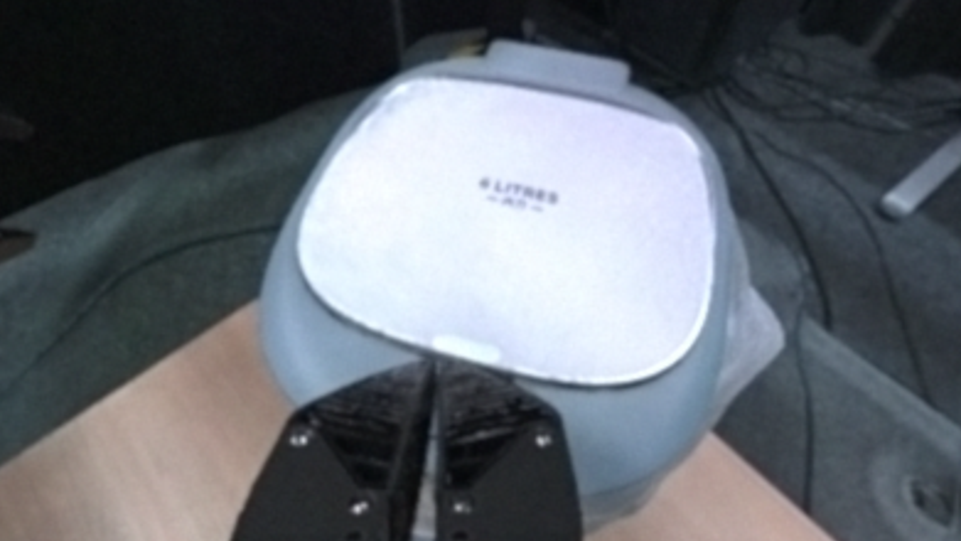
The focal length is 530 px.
To grasp the spot at pixel (701, 434), the jaws have to slide right.
Per the wrist feed, pointing the jaws at the spot at pixel (701, 434) needs a move down.
The spot at pixel (701, 434) lies ahead of the gripper tips, along the gripper axis, by 57 mm.
